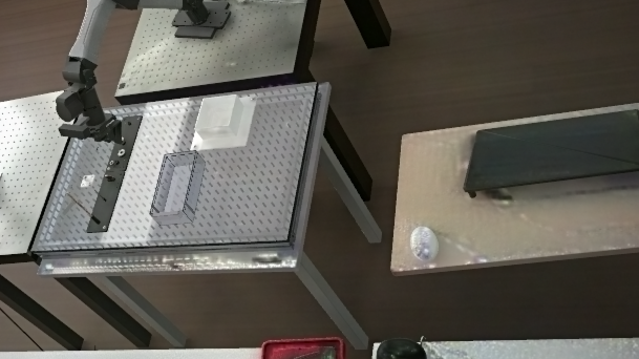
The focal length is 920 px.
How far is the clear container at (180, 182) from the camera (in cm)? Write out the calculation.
Real span: about 20.9 cm
Opposite edges: (169, 224), (186, 151)
Span in pixels = sqrt((186 - 169)^2 + (224 - 151)^2) = 75 px
Distance = focal length * real span / span in pixels = 920 * 20.9 / 75 = 256.4 cm
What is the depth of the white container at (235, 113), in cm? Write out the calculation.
Real span: about 15.4 cm
Opposite edges: (218, 148), (229, 95)
Span in pixels = sqrt((229 - 218)^2 + (148 - 95)^2) = 54 px
Distance = focal length * real span / span in pixels = 920 * 15.4 / 54 = 262.4 cm
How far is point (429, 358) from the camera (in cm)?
199.6
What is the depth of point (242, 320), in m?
3.11
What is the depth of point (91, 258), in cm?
257.9
